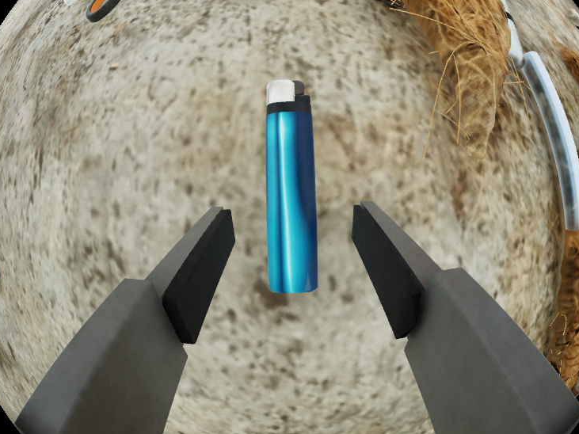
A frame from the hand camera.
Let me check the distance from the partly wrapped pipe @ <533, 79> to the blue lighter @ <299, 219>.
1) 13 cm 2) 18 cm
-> 2)
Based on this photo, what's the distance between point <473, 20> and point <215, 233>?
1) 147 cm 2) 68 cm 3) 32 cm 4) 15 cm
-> 4)
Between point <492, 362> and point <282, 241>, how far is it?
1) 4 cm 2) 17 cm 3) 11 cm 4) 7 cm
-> 4)
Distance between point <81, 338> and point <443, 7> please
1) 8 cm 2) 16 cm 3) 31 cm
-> 2)
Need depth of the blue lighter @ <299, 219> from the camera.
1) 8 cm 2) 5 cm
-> 1)
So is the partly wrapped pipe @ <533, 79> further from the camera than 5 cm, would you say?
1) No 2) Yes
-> 2)
